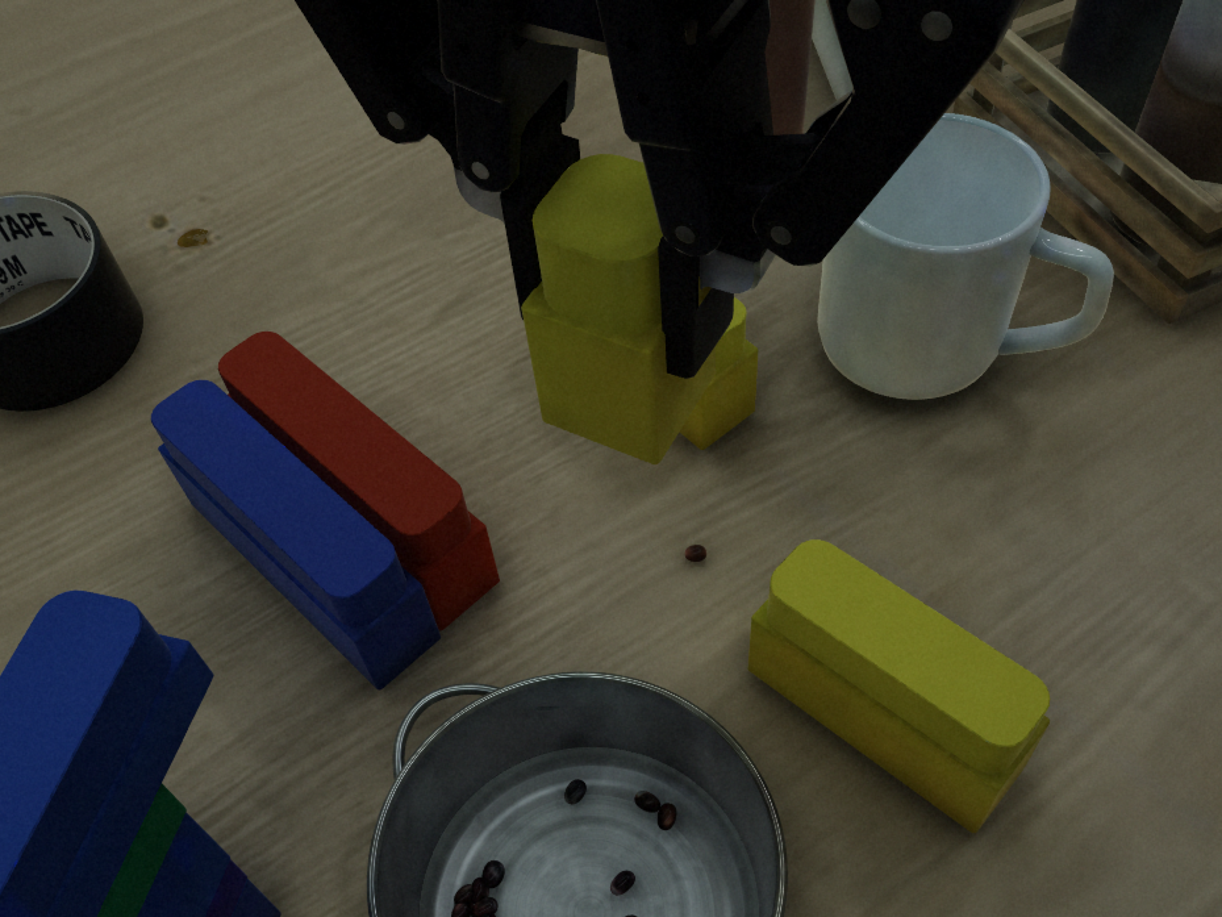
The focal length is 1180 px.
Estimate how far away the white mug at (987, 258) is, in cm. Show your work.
Actual size ≈ 10.0 cm
Edge pixels: (876, 393), (1049, 185)
Size in pixels = √((1049 − 876)² + (393 − 185)²) = 271 px
Depth = focal length × actual size / size in pixels = 1180 × 10.0 / 271 = 43.5 cm
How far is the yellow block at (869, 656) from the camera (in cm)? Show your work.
Actual size ≈ 9.5 cm
Edge pixels: (769, 583), (1023, 768)
Size in pixels = √((1023 − 769)² + (768 − 583)²) = 314 px
Depth = focal length × actual size / size in pixels = 1180 × 9.5 / 314 = 35.7 cm
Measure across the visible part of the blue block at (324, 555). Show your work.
Actual size ≈ 13.7 cm
Edge pixels: (167, 398), (422, 653)
Size in pixels = √((422 − 167)² + (653 − 398)²) = 361 px
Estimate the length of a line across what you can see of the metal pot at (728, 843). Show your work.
Actual size ≈ 12.2 cm
Edge pixels: (368, 861), (787, 861)
Size in pixels = 787 − 368 = 419 px
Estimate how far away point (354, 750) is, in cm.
42.7
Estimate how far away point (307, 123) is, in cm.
63.3
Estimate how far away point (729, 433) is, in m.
0.494
